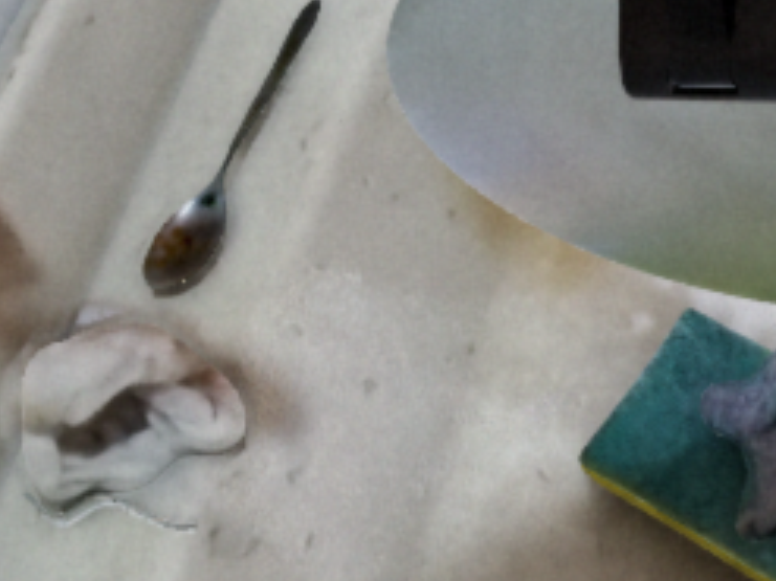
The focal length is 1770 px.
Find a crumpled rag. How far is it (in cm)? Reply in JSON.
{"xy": [92, 409], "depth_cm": 62.8}
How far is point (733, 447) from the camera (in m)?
0.670
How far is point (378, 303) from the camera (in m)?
0.705
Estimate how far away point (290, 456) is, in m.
0.651
